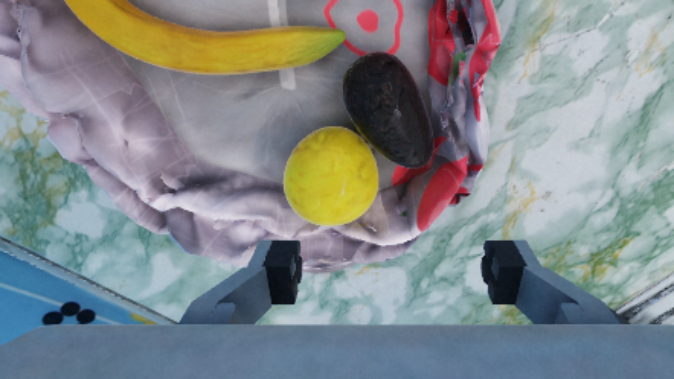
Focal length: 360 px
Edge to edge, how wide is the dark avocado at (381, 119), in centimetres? It's about 4.9 centimetres across.
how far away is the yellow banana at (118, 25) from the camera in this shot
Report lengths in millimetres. The camera is 229 millimetres from the yellow banana at (118, 25).
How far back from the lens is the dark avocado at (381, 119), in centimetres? The depth is 22.9 centimetres.
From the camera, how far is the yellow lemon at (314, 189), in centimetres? Roughly 24.2 centimetres from the viewpoint.
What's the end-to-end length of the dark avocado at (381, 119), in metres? My estimate is 0.084 metres.
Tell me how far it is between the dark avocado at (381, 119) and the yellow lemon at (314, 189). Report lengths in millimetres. Best guess: 65 millimetres.
